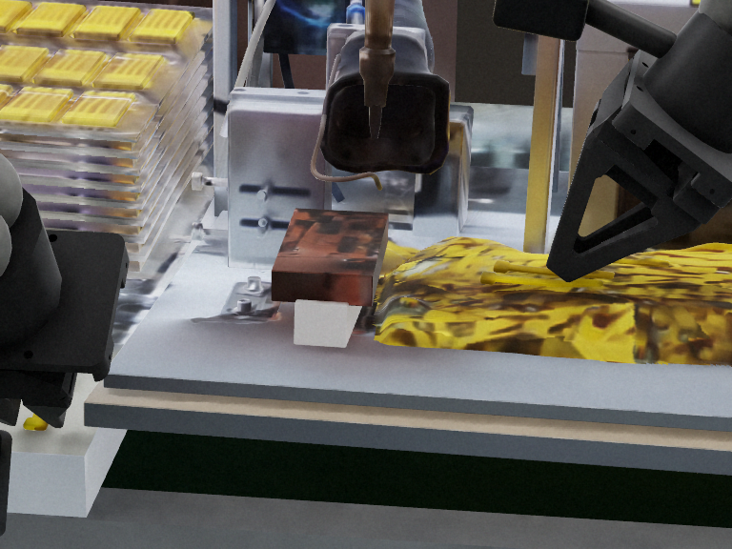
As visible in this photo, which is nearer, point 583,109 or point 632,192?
point 632,192

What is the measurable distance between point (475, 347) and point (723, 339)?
4.65 inches

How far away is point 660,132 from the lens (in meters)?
0.91

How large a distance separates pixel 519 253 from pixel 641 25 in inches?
6.40

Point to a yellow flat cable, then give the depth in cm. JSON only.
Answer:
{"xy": [490, 279], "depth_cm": 100.0}

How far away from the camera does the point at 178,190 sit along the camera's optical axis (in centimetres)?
119.7

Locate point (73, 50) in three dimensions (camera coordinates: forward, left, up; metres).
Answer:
(1.217, 0.175, 0.135)

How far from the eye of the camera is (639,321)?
0.97 meters

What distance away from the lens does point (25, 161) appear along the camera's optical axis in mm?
1085

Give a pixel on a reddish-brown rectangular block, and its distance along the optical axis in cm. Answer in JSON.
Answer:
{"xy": [309, 248], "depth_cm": 98.7}

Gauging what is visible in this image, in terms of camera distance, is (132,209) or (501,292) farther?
(132,209)

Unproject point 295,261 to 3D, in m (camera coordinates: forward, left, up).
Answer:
(0.971, 0.034, 0.006)

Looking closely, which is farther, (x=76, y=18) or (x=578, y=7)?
(x=76, y=18)

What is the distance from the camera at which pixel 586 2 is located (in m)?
0.93

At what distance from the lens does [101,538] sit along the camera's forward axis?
2.987 feet

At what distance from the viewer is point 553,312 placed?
0.97 metres

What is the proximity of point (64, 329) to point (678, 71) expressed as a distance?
0.31 m

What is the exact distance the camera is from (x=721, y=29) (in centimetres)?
91.9

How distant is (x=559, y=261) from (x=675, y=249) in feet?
0.38
